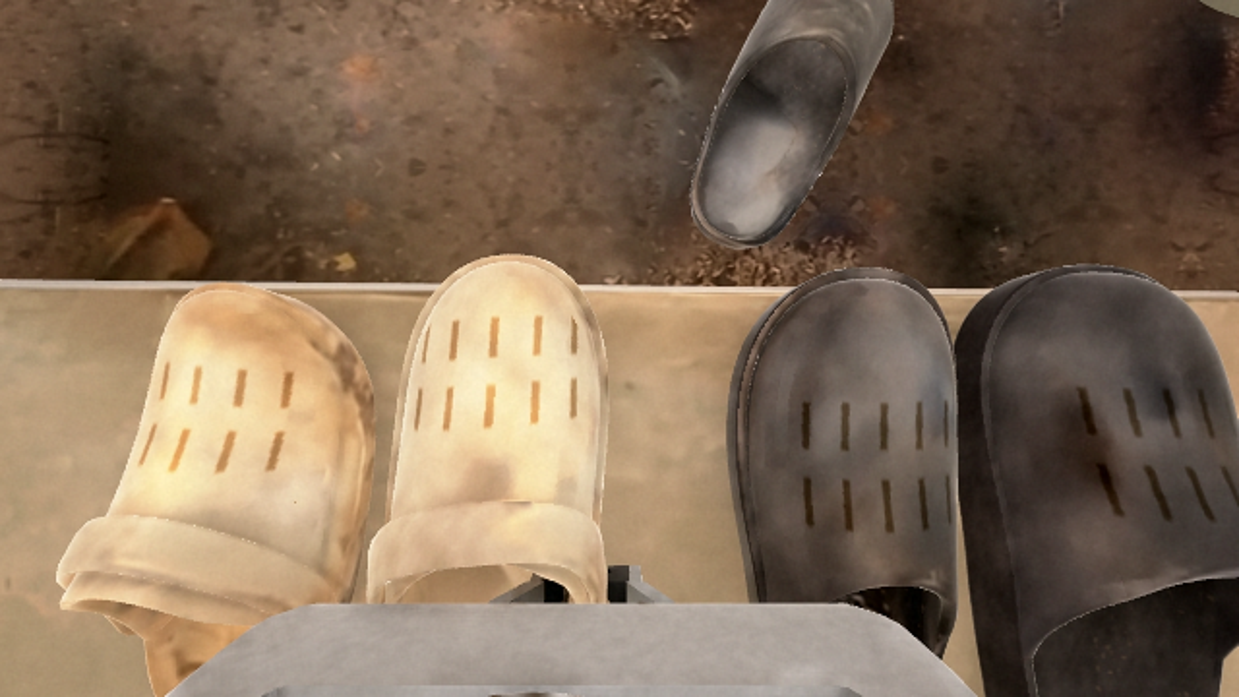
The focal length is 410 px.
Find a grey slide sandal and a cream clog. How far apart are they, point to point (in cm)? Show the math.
Grey slide sandal: at (759, 117), depth ≈ 35.6 cm
Cream clog: at (539, 467), depth ≈ 15.4 cm
Offset across the image ≈ 28.6 cm
Depth offset = 35.6 - 15.4 = 20.2 cm
Straight-line distance = sqrt(offset across the image^2 + depth offset^2) = sqrt(28.6^2 + 20.2^2) = 35.0 cm
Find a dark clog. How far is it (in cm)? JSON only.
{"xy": [806, 459], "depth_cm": 18.9}
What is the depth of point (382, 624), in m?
0.126
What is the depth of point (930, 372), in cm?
19.0
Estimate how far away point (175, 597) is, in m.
0.153
